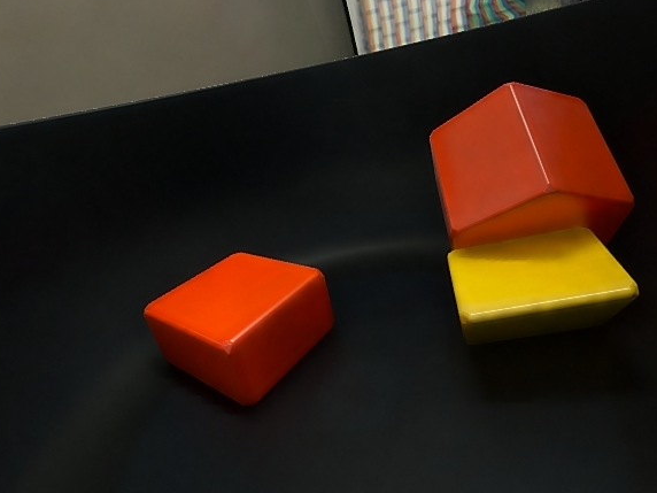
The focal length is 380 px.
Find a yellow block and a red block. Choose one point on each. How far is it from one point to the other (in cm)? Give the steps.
Yellow block: pixel (582, 277), depth ≈ 6.2 cm
Red block: pixel (250, 306), depth ≈ 7.9 cm
Gap across the image ≈ 6.1 cm
Depth gap = 7.9 - 6.2 = 1.7 cm
Total distance = sqrt(gap across the image^2 + depth gap^2) = sqrt(6.1^2 + 1.7^2) = 6.3 cm
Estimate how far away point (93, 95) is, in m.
0.510
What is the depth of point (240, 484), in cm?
6.1
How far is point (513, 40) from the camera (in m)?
0.107
